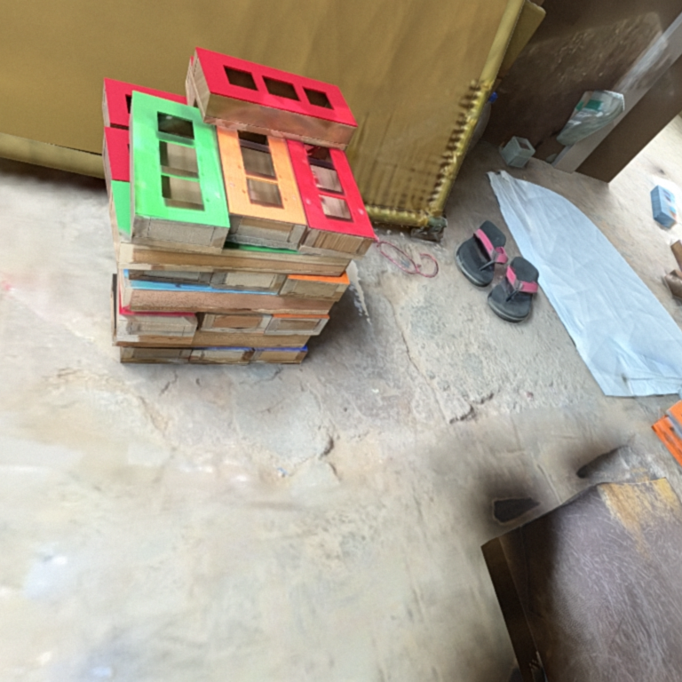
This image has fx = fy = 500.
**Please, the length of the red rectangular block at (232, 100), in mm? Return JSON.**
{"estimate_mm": 194}

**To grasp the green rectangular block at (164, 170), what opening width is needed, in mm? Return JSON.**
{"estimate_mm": 84}

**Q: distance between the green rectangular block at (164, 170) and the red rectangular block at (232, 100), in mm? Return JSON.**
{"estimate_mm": 121}

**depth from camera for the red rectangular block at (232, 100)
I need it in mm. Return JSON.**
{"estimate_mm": 530}

